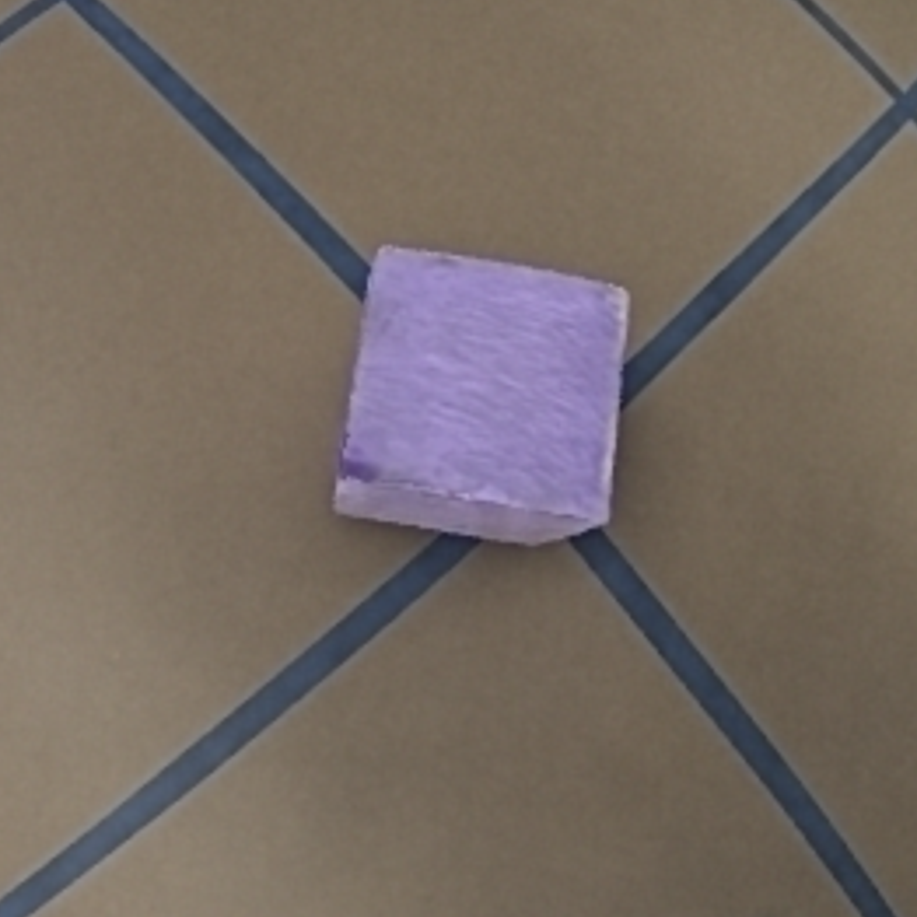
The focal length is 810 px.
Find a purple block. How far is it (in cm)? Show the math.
Pixel: (509, 358)
Edge pixels: (353, 380), (615, 417)
Size in pixels = sqrt((615 - 353)**2 + (417 - 380)**2) = 265 px
Physical size ~ 5.9 cm
Distance = focal length * physical size / size in pixels = 810 * 5.9 / 265 = 18.0 cm
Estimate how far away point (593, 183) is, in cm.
24.8
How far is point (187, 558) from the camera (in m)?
0.23
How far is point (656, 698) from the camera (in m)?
0.22
